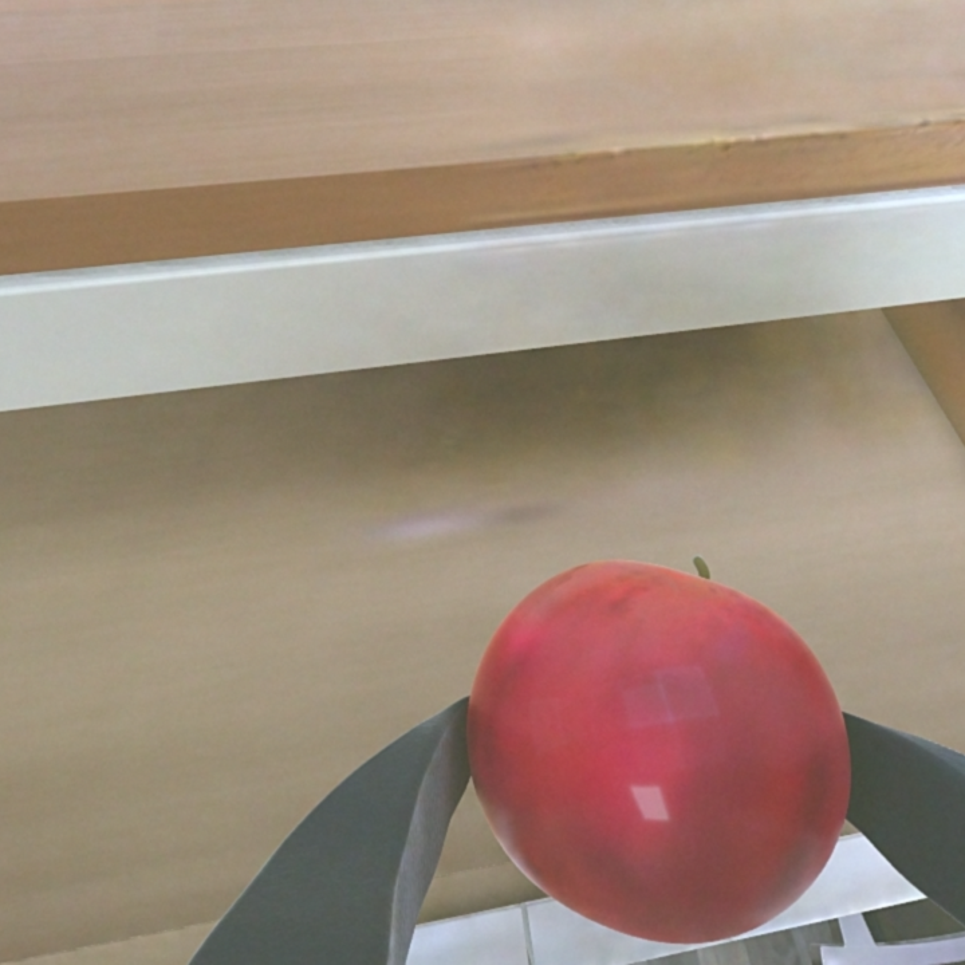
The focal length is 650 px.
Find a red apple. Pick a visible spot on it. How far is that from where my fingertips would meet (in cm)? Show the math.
Where the fingertips would meet: at (638, 730), depth ≈ 15.1 cm
Red apple: at (725, 741), depth ≈ 10.5 cm
Forward = object depth - fingertip depth = 10.5 - 15.1 = -4.6 cm
Right of the fingertips ≈ 0.6 cm
Down from the fingertips ≈ -1.6 cm
Distance = √(forward² + right² + down²) = √((-4.6)² + 0.6² + (-1.6)²) = 4.9 cm
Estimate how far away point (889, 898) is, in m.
0.197
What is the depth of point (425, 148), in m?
0.227
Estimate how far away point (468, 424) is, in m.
0.412
